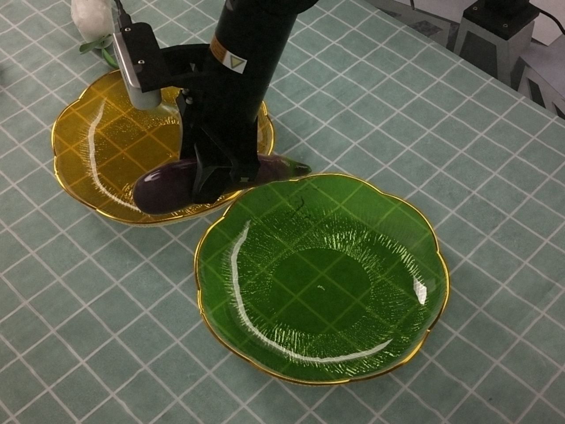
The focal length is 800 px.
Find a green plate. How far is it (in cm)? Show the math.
Position in the image: (292, 275)
Opposite edges: (197, 298), (445, 262)
Apparent span = √((445 − 197)² + (298 − 262)²) = 251 px
Real span ≈ 24.7 cm
Distance = focal length × real span / apparent span = 800 × 24.7 / 251 = 78.7 cm
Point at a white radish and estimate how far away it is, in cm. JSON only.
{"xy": [94, 19], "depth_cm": 101.1}
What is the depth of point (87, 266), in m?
0.837
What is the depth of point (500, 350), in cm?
76.8
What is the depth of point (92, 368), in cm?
76.4
